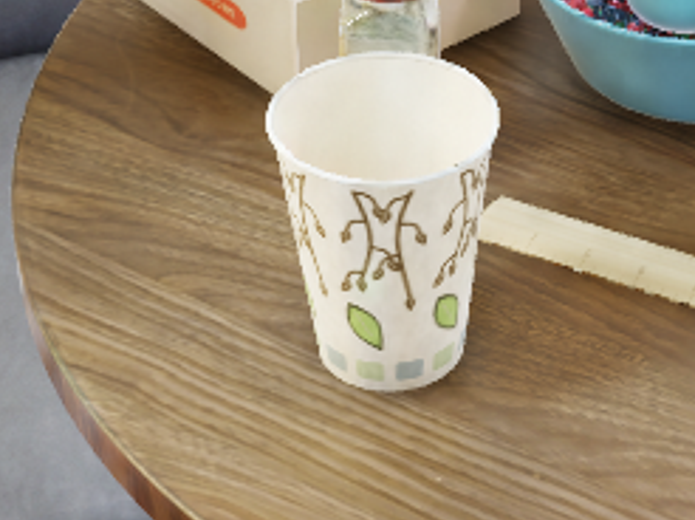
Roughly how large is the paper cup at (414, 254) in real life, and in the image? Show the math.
Real size ~ 13.1 cm
Edge pixels: (367, 54), (443, 375)
Size in the image = sqrt((443 - 367)**2 + (375 - 54)**2) = 330 px
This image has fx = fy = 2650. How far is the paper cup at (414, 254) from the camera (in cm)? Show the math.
Depth = focal length * real size / size in the image = 2650 * 13.1 / 330 = 105.2 cm
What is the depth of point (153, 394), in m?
1.042
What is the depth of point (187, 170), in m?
1.161
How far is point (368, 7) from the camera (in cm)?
111.5
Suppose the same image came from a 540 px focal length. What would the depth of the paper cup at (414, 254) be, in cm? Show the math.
Depth = focal length * real size / size in the image = 540 * 13.1 / 330 = 21.4 cm
